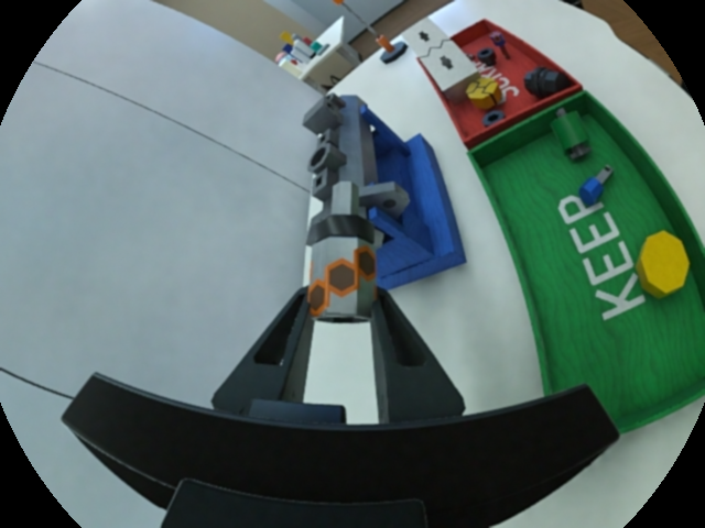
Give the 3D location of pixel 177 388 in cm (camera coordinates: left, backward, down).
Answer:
(19.2, -21.9, 13.7)

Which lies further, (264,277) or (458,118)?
(264,277)

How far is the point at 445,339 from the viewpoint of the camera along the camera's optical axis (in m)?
0.210

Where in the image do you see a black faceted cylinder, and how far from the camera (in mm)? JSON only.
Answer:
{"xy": [543, 86], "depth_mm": 160}

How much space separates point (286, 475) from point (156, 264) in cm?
31.2

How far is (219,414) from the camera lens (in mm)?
32

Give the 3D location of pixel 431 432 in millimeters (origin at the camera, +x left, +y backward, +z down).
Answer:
(-11, -31, 25)

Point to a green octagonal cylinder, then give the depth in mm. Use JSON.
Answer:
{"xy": [575, 132], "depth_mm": 135}

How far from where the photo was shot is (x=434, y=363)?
6.2 cm

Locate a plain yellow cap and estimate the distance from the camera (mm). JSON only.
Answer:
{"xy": [648, 267], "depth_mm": 85}

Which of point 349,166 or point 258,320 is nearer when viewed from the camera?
point 349,166

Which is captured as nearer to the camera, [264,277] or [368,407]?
[368,407]

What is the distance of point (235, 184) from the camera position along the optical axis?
1.196ft

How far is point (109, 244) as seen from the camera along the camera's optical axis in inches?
8.02

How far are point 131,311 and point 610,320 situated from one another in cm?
42.5

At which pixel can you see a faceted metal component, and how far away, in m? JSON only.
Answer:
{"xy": [333, 301], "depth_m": 0.090}

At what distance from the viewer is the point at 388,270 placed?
0.763 ft

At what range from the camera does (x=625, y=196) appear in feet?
0.385

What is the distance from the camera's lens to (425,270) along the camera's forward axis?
23.0 centimetres

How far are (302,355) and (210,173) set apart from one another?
14.35 inches

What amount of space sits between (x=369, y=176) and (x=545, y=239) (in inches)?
5.87

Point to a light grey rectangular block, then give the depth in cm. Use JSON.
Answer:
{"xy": [429, 46], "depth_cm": 24.9}
